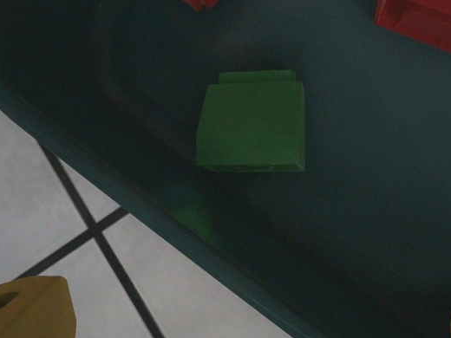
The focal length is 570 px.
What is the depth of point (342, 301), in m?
0.172
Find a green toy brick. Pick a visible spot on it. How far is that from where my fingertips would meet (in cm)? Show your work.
Where the fingertips would meet: at (257, 299), depth ≈ 9.6 cm
Green toy brick: at (241, 119), depth ≈ 17.7 cm
Forward = object depth − fingertip depth = 17.7 − 9.6 = 8.1 cm
Right of the fingertips ≈ -0.1 cm
Down from the fingertips ≈ -3.8 cm
Distance = √(forward² + right² + down²) = √(8.1² + (-0.1)² + (-3.8)²) = 8.9 cm
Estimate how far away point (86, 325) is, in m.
0.215
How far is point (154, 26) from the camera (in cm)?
21.4
